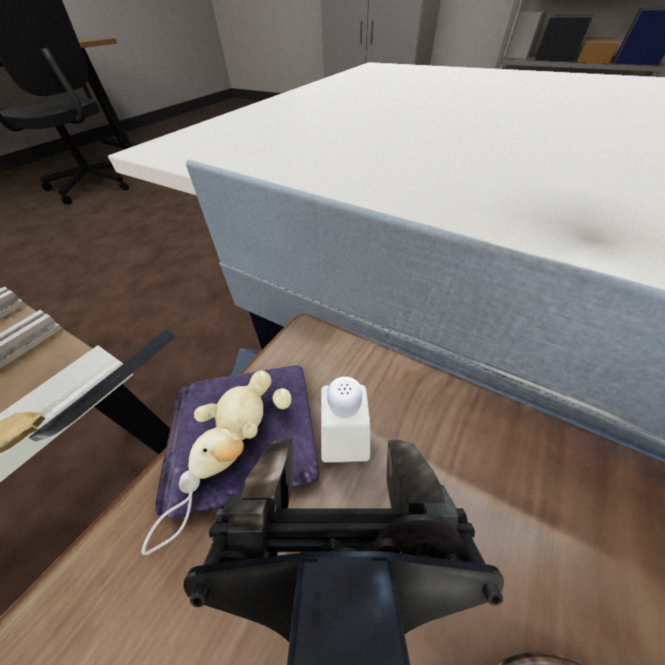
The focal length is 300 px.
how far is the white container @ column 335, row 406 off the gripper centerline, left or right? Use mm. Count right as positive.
-2
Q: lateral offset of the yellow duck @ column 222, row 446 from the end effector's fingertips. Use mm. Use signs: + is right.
-73
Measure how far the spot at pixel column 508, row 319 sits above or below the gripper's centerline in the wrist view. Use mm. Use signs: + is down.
-63
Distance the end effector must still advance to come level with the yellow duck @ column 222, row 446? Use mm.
28
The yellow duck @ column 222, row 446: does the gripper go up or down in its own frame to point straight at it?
down
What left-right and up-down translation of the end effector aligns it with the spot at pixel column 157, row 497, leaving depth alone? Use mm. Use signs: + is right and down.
(-124, 54)
